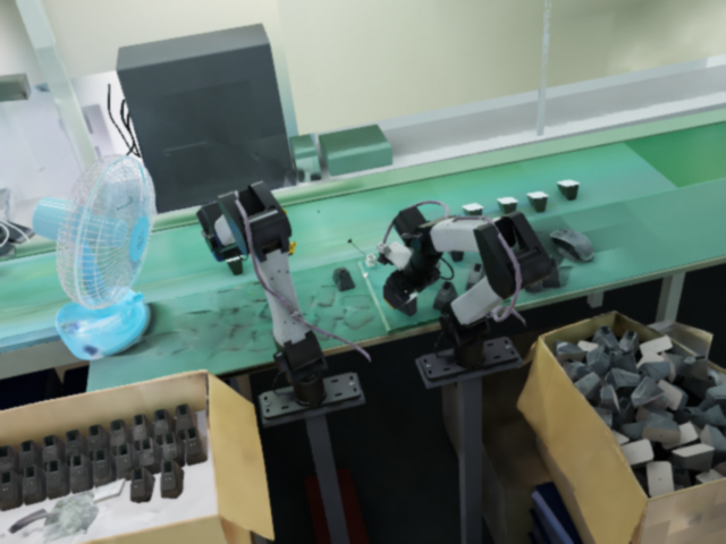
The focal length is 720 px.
<question>Tell me how much more distant the blue desk fan at [114, 328] is than the dock at [60, 483].</question>
<answer>about 0.29 m</answer>
<question>Give me the depth of the charger at [600, 360].</question>
<answer>about 1.52 m</answer>
<question>Please determine how far apart the dock at [60, 483] and the blue desk fan at [114, 328] are.</question>
<answer>about 0.40 m</answer>
<question>Depth estimate for the spot at pixel [19, 273], please.</question>
<answer>about 1.96 m</answer>
<question>Is the spot at pixel [693, 325] nearer the camera than the spot at pixel [525, 169], or is it the reverse?</question>
<answer>the spot at pixel [525, 169]</answer>
